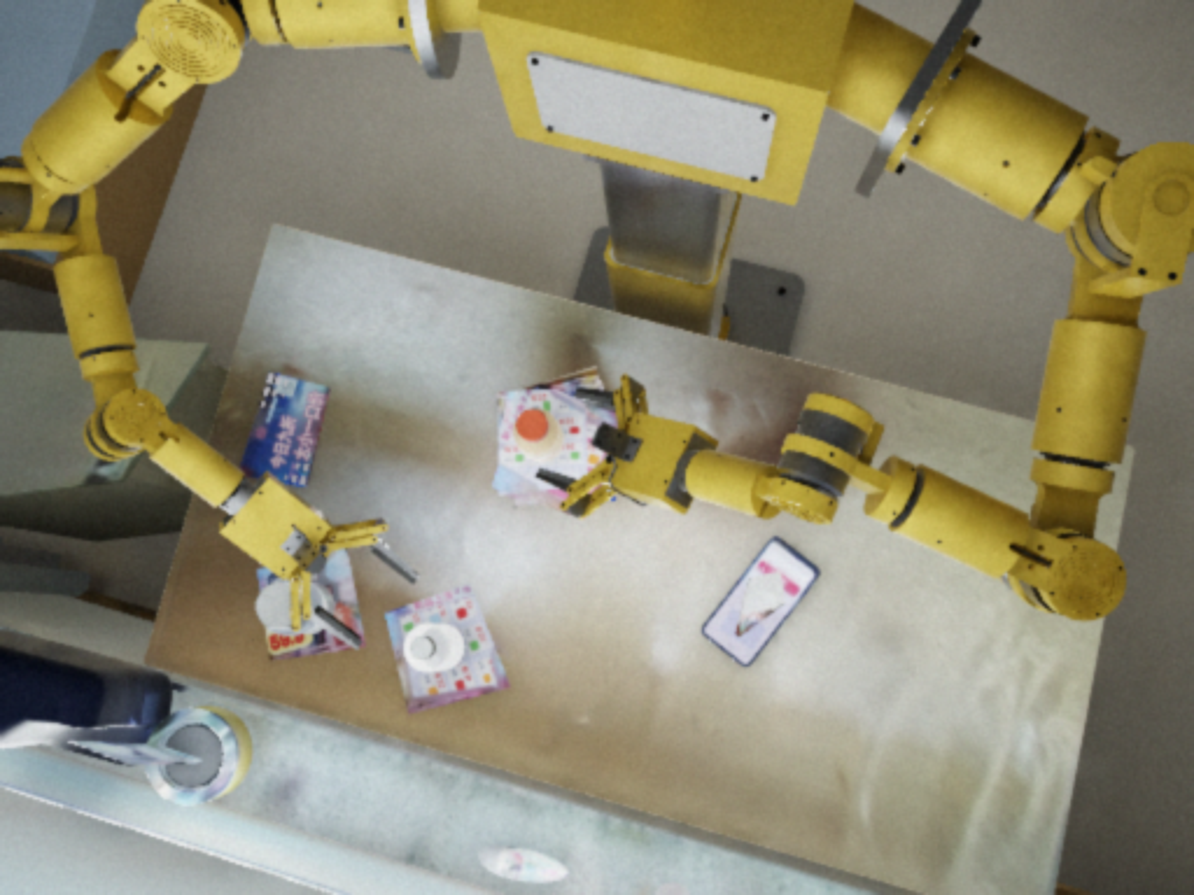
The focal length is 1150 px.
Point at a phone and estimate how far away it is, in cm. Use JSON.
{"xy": [745, 649], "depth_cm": 147.8}
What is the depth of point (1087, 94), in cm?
235.4
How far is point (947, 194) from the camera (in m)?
2.337
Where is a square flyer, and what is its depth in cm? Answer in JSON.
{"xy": [460, 602], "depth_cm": 151.7}
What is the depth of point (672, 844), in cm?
129.6
